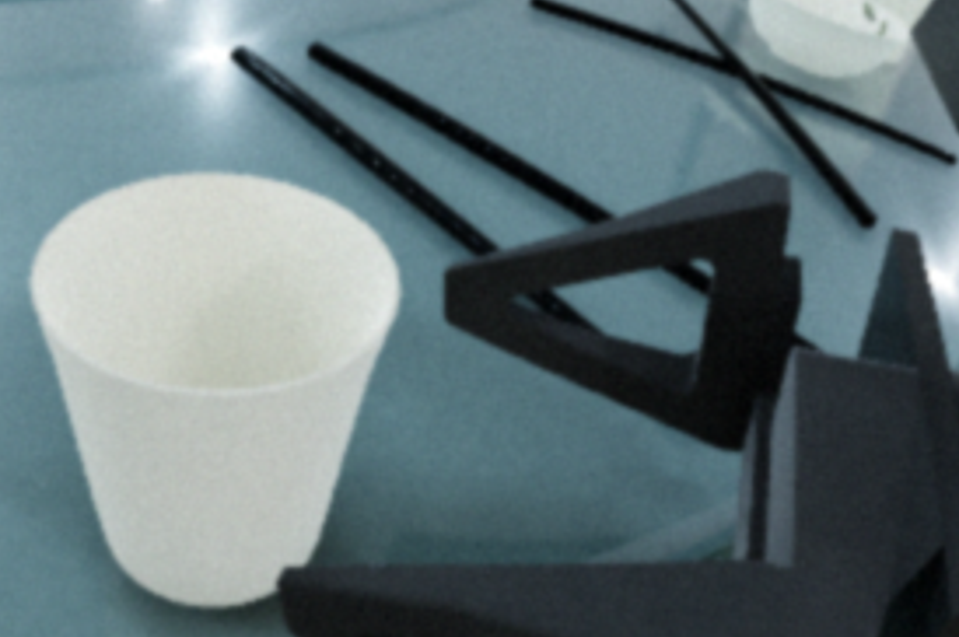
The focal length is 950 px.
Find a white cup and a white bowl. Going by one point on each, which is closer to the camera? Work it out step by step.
White cup: at (239, 411), depth: about 14.6 cm
White bowl: at (834, 47), depth: about 52.9 cm
Comparison: 14.6 < 52.9
Closer: white cup
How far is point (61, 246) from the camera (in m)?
0.17
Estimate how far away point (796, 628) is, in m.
0.11
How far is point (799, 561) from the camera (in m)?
0.11
